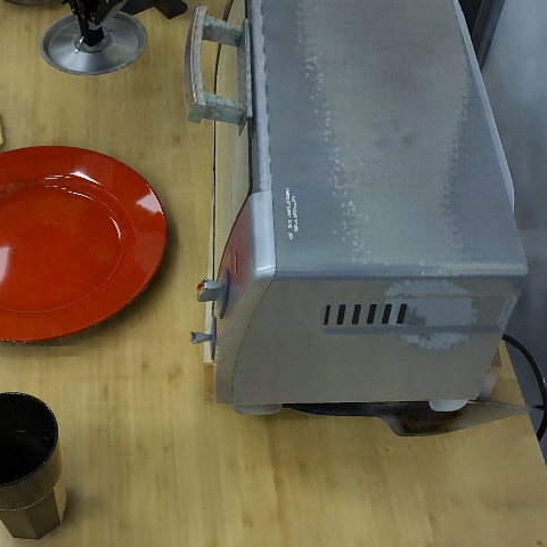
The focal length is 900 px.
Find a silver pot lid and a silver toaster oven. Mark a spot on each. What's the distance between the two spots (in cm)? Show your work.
Silver pot lid: pixel (103, 56), depth ≈ 100.8 cm
Silver toaster oven: pixel (358, 255), depth ≈ 62.4 cm
Gap across the image ≈ 34.9 cm
Depth gap = 100.8 - 62.4 = 38.4 cm
Distance = √(gap across the image² + depth gap²) = √(34.9² + 38.4²) = 51.9 cm
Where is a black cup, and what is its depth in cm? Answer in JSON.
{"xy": [18, 467], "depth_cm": 74.0}
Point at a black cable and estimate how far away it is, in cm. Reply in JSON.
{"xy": [545, 423], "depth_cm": 85.5}
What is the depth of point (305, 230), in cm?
63.5
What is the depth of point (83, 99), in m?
1.067
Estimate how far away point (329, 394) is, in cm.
73.8
